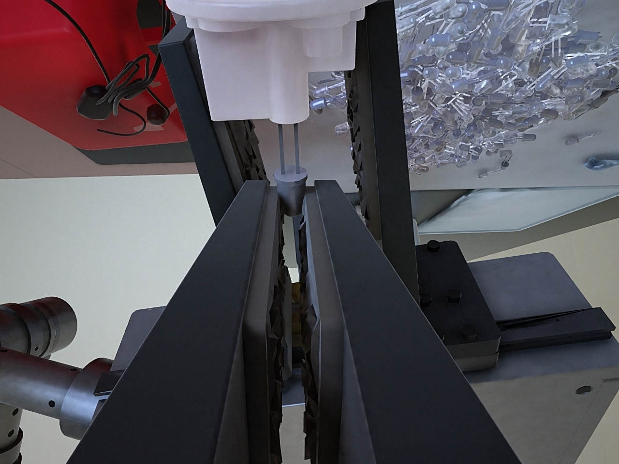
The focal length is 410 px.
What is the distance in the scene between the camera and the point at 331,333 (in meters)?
0.035

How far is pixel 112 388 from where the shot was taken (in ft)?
0.392

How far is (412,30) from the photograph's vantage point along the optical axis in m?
0.171

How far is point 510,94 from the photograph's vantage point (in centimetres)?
21.3

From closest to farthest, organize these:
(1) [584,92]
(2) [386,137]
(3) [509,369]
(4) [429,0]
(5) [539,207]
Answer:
1. (2) [386,137]
2. (3) [509,369]
3. (4) [429,0]
4. (1) [584,92]
5. (5) [539,207]

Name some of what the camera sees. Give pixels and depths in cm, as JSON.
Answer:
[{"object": "led", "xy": [290, 196], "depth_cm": 6.9}, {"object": "small blue scrap", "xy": [591, 164], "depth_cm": 34.8}]

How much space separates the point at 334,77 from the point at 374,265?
176 millimetres

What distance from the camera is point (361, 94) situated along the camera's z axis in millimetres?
67

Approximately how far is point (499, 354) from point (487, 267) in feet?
0.113

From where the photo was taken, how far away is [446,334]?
0.104 m

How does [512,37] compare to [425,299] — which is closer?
[425,299]

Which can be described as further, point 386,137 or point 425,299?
point 425,299

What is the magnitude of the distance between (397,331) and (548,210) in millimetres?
622

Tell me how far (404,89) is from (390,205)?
151 mm

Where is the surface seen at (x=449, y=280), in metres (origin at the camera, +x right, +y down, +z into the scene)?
(0.040, 0.014, 0.117)

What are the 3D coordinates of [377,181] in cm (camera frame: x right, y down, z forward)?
(1.3, -1.0, 7.8)

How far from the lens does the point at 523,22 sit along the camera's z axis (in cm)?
16.6

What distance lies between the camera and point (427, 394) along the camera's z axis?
0.026 meters
